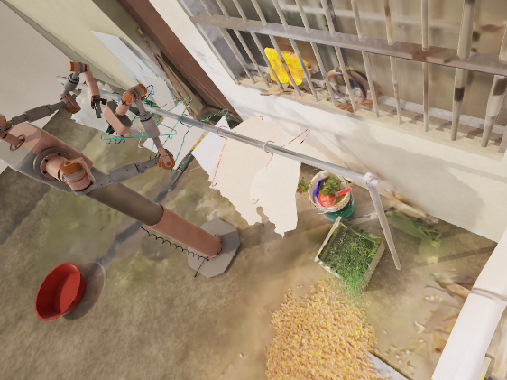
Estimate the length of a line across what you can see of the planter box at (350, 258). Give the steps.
Actual size ~ 42.1 cm
Opposite edges: (336, 284), (365, 231)
Size in pixels = sqrt((365 - 336)**2 + (284 - 231)**2) = 60 px
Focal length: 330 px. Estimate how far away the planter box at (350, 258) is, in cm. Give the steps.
Depth = focal length * actual size / size in pixels = 330 * 42.1 / 60 = 231.6 cm
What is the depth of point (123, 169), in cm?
152.1
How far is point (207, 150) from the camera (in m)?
1.909
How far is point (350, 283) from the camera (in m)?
2.168
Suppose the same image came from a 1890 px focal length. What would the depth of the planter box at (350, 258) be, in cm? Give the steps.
Depth = focal length * actual size / size in pixels = 1890 * 42.1 / 60 = 1326.2 cm
